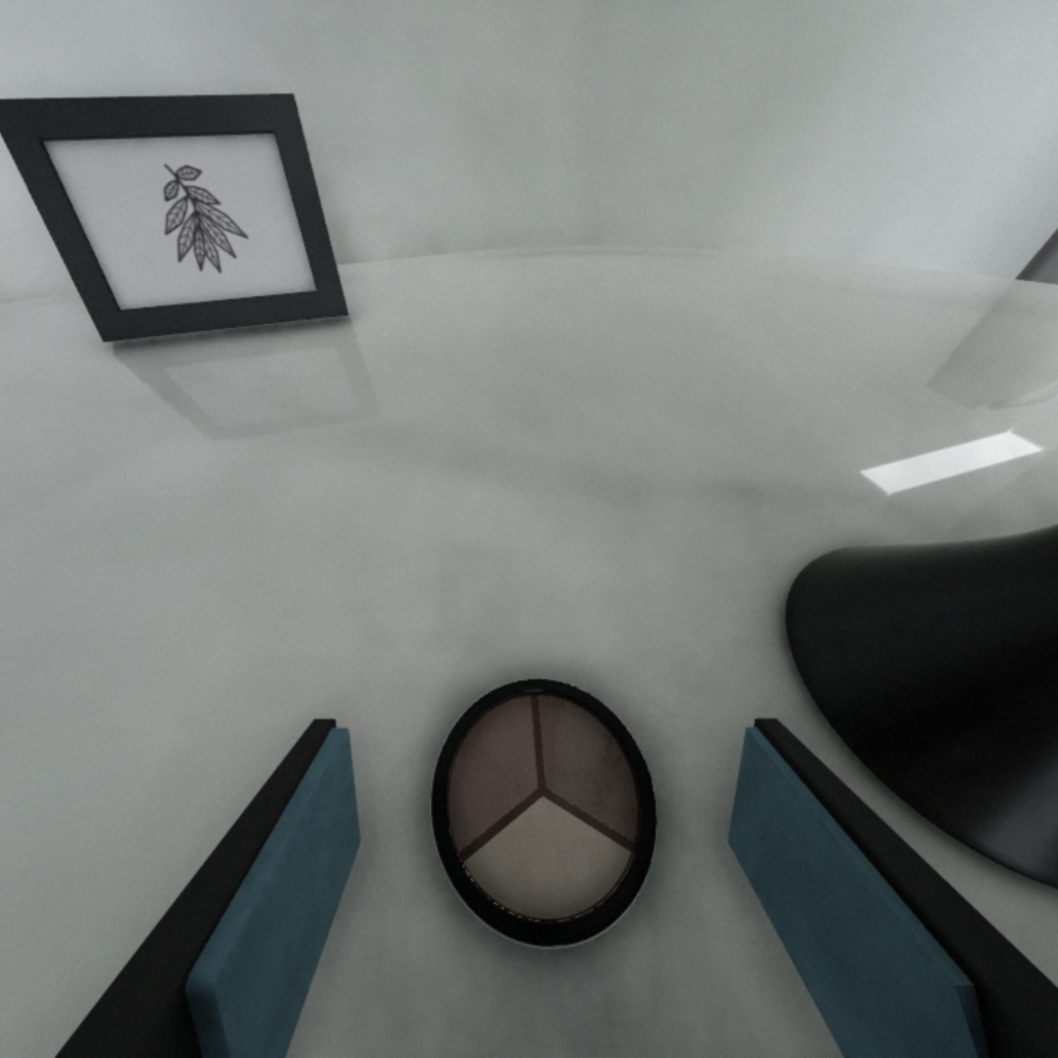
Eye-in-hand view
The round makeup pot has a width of 4.8 cm.
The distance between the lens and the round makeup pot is 8.6 cm.
